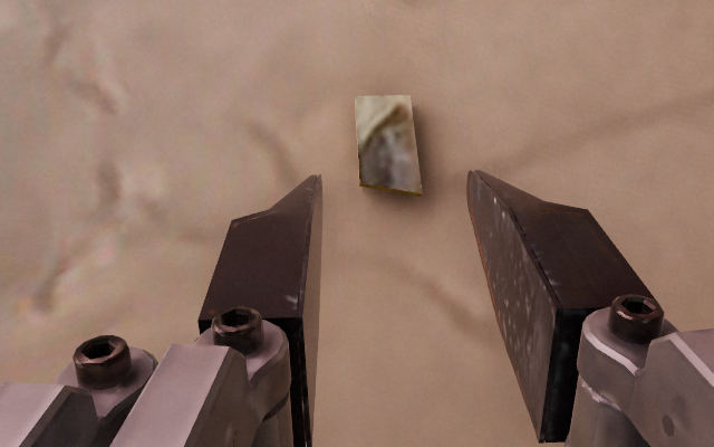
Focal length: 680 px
Prompt: Find the depth of the small mottled chip at <394, 133>. (in cm) Roughly is fine. Answer in a sentence.
Response: The range from the camera to the small mottled chip at <394, 133> is 16cm.

Prompt: Has the spot at pixel <245, 264> got more than 20cm of space between it and the camera? (yes/no)
Response: No

Prompt: How far is the spot at pixel <224, 255> from where the picture was taken (cm)? Roughly is fine. Answer in a sentence.
Response: The spot at pixel <224, 255> has a depth from the camera of 9cm.

Prompt: I want to know how far the spot at pixel <513, 360> is from the camera. (in cm) Roughly is fine. Answer in a sentence.
Response: From the lens, the spot at pixel <513, 360> is about 10cm away.

Prompt: How much distance lies between the spot at pixel <634, 346> and the small mottled chip at <394, 133>, point to point (cm)? Roughly is fine. Answer in a sentence.
Response: The small mottled chip at <394, 133> lies at a distance from the spot at pixel <634, 346> of about 10cm.

